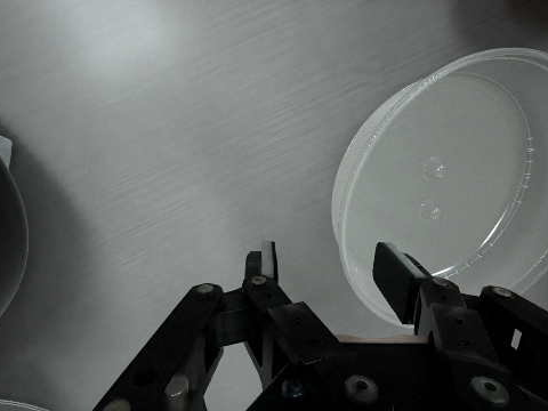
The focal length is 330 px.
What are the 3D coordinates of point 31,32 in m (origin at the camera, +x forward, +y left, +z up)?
(0.220, 0.166, 0.118)

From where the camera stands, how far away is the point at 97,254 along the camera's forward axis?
11.12 inches

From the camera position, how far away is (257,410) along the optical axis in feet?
0.23

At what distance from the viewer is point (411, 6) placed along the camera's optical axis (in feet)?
0.91

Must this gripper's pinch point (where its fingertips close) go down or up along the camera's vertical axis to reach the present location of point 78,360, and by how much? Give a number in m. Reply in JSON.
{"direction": "down", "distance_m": 0.124}

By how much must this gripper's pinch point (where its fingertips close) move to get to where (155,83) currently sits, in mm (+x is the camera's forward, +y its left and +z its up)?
(82, 116, 120)

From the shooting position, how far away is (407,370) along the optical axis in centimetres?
8.2

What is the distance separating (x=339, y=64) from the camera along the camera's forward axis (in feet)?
0.92

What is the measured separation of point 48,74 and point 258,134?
0.16 metres

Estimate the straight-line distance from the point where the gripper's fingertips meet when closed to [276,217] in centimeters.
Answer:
14.9

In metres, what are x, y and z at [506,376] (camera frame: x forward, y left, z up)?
(0.070, -0.049, -0.036)

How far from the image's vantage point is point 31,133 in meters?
0.24

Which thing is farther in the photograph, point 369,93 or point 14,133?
point 369,93

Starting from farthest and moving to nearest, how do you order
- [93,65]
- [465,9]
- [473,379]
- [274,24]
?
[465,9] → [274,24] → [93,65] → [473,379]

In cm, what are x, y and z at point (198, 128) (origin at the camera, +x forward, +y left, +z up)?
(26.8, 6.3, 6.4)

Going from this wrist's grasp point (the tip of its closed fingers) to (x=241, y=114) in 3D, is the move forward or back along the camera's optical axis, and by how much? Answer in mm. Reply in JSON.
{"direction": "forward", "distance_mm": 106}

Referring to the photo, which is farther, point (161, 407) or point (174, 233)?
point (174, 233)

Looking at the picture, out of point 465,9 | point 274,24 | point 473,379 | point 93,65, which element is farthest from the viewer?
point 465,9

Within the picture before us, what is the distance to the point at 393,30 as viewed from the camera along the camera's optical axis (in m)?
0.28

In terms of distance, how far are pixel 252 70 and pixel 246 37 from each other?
2.4cm

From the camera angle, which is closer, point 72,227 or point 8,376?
point 72,227

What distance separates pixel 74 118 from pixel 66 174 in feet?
0.15

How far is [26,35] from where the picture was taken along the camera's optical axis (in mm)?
220

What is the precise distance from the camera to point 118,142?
256mm

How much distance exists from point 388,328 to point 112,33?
41.1 cm

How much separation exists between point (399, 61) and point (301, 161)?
122 mm

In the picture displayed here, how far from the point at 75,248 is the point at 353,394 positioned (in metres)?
0.28
